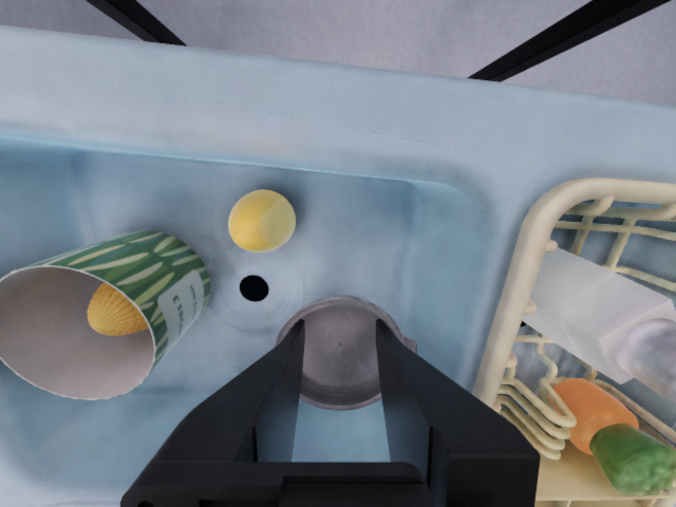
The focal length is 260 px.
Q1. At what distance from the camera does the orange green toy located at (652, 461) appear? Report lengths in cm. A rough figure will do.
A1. The orange green toy located at (652, 461) appears at a camera distance of 12 centimeters.

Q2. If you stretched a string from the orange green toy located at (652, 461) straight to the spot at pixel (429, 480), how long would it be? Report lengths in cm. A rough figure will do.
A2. Straight-line distance, the orange green toy located at (652, 461) to the spot at pixel (429, 480): 14 centimeters.

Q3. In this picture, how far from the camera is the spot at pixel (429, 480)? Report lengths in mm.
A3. The camera sees the spot at pixel (429, 480) at a depth of 67 millimeters.

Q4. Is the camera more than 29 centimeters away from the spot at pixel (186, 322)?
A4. No

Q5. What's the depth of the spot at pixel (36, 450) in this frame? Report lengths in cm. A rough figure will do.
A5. From the viewpoint of this photo, the spot at pixel (36, 450) is 13 centimeters away.

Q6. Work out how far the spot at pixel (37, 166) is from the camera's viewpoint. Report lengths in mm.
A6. The z-distance from the camera to the spot at pixel (37, 166) is 119 millimeters.

